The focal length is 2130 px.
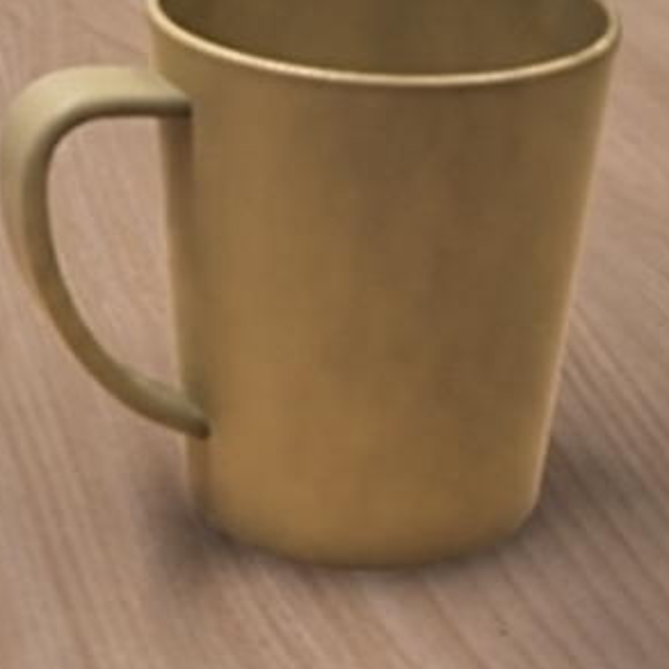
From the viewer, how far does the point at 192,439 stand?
0.41m

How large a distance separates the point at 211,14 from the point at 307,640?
123mm

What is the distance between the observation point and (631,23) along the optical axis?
2.372 ft

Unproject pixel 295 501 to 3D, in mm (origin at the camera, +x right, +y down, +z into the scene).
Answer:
(-7, 31, 396)

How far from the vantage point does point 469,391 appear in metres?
0.39

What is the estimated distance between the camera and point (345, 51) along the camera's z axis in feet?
1.43

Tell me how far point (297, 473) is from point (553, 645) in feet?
0.18

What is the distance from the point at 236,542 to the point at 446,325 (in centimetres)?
6.5

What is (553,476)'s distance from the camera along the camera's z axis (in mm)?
437

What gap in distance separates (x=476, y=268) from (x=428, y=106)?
0.03 metres

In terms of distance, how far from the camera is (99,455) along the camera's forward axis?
43.8 cm

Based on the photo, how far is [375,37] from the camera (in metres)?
0.43

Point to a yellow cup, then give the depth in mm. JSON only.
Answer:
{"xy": [398, 423], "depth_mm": 384}

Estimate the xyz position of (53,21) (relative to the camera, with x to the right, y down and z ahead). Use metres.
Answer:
(-0.092, -0.103, 0.698)

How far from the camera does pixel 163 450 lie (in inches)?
17.34
